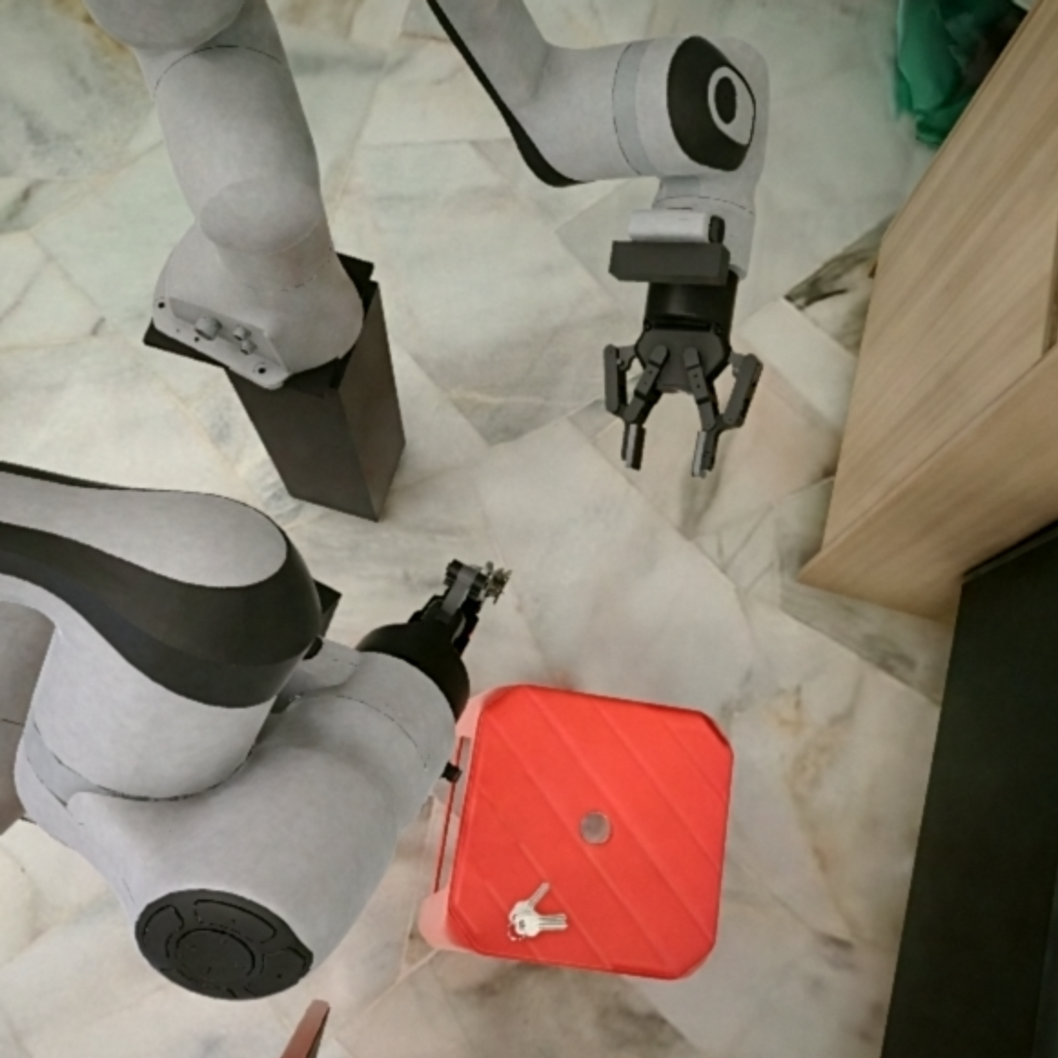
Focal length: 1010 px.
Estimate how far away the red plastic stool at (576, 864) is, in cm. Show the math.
Actual size ~ 27.7 cm
Edges: (561, 966), (603, 695)
Size in the image = sqrt((603 - 561)**2 + (966 - 695)**2) = 274 px
Distance = focal length * actual size / size in the image = 1010 * 27.7 / 274 = 102.1 cm
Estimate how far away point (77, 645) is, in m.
0.395
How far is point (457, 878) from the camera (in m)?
1.023
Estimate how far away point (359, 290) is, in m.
1.129
